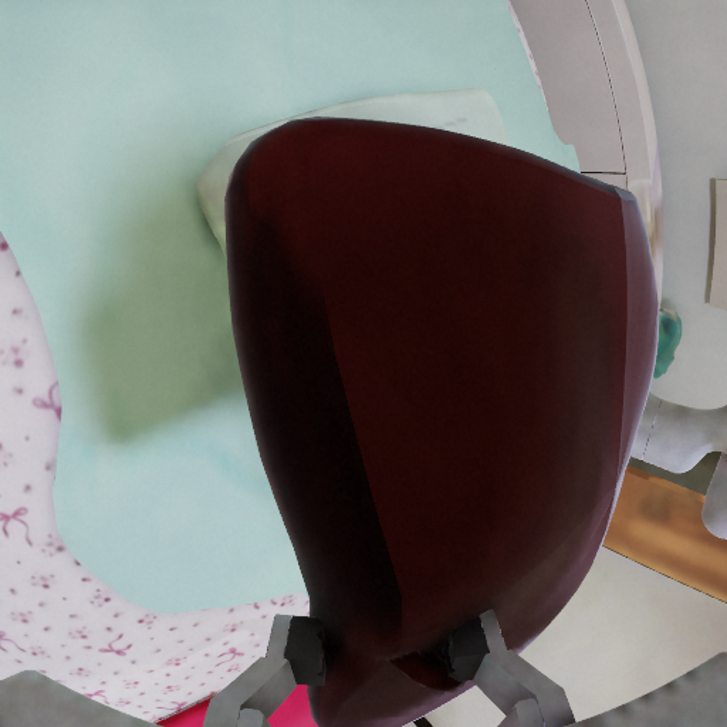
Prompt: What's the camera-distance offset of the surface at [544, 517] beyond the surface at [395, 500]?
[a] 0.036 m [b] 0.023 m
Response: b

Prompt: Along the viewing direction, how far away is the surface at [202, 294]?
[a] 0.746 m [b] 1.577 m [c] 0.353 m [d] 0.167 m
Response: d

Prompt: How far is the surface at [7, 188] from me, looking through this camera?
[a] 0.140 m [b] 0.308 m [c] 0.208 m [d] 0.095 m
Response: d

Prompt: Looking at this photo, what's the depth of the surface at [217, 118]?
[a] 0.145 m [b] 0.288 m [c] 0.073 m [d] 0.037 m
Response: a

